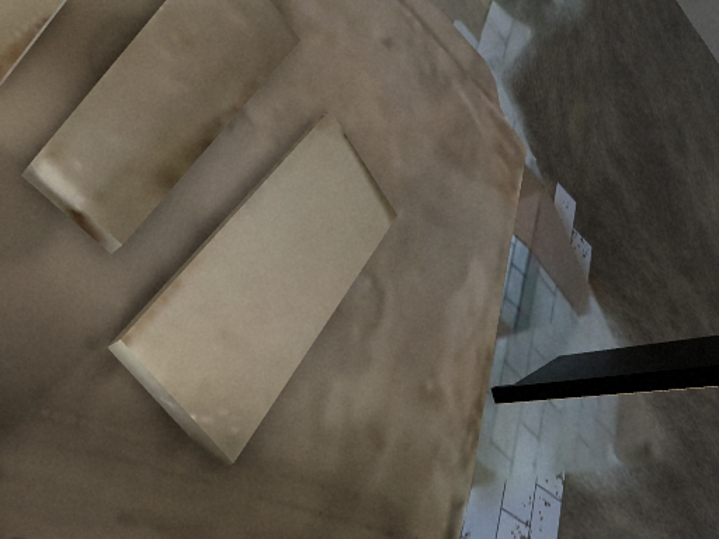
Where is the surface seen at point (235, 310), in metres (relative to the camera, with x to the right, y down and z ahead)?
(-0.060, 0.020, 0.308)

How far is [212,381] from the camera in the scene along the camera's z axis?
29.1 cm

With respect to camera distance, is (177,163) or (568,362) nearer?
(177,163)

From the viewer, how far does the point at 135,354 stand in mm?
271

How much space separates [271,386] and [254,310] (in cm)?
3.8

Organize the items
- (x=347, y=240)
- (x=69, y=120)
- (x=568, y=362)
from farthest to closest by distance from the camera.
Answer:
(x=568, y=362), (x=347, y=240), (x=69, y=120)

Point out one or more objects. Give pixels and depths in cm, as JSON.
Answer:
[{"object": "black slab", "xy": [579, 375], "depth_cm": 170.3}, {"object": "short beige offcut", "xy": [209, 350], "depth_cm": 29.4}]

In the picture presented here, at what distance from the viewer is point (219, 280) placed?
30.7cm

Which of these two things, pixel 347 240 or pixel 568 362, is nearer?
pixel 347 240

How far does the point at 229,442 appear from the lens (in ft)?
0.948

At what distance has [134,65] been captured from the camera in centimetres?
30.7

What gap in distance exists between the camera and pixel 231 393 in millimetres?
296

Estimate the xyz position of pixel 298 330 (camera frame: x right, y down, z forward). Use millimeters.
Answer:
(-32, 32, 330)

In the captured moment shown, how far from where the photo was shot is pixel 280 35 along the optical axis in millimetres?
377

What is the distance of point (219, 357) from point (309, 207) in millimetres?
104

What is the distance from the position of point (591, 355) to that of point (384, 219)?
1682mm

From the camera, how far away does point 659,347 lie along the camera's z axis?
1.767m
